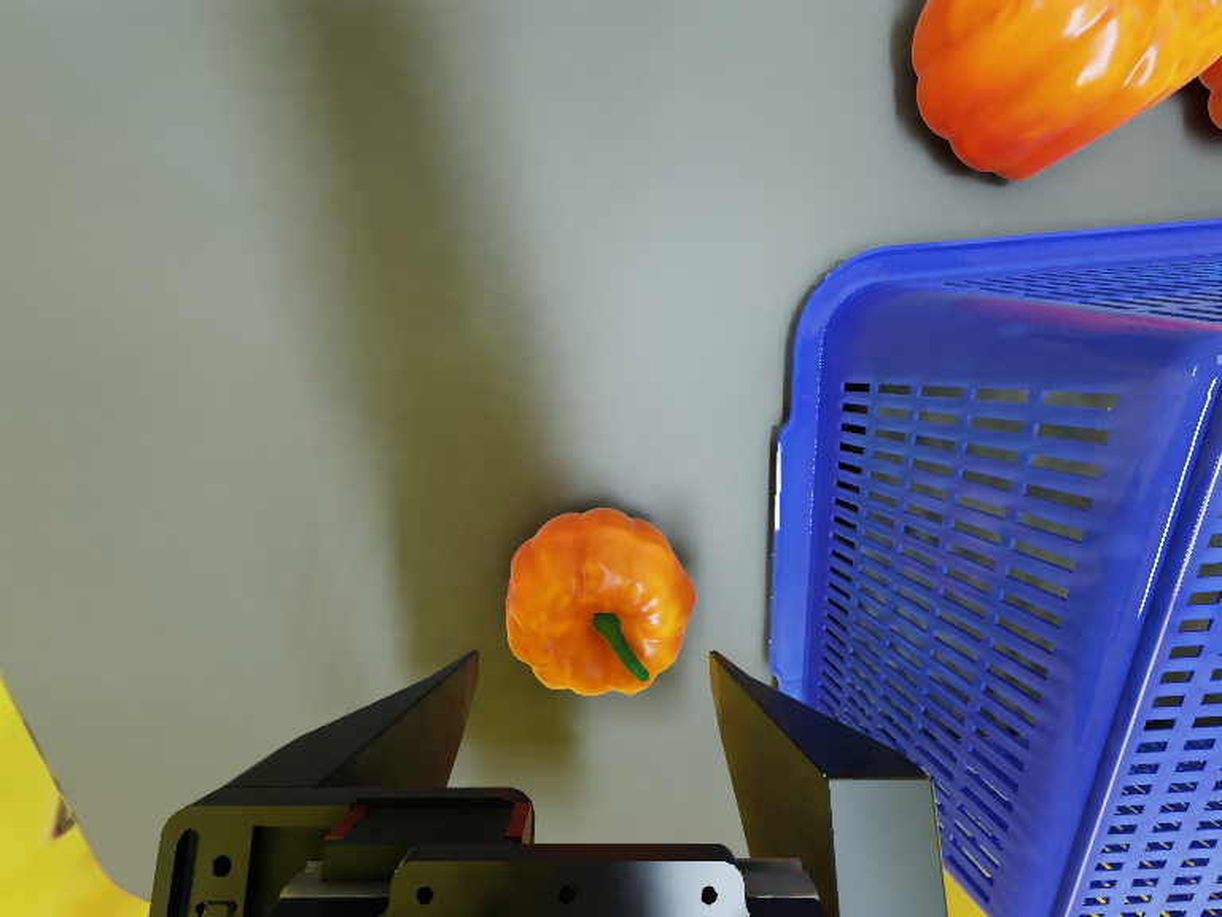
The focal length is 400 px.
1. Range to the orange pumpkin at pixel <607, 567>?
0.149 m
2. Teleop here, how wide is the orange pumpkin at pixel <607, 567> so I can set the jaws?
0.077 m
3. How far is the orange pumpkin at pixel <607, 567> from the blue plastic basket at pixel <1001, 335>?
0.137 m
